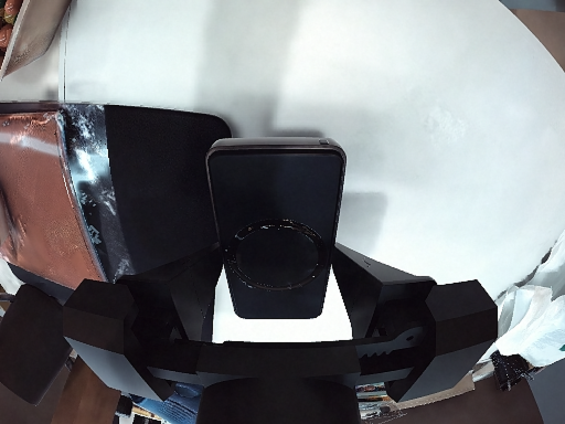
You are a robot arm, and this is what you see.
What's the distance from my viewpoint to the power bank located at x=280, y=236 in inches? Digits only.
5.7
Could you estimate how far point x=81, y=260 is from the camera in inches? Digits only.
8.1
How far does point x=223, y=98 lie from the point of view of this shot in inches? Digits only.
5.6
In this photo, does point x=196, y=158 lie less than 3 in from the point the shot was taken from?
no
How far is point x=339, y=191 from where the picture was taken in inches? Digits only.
5.1
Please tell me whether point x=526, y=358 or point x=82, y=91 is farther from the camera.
point x=526, y=358
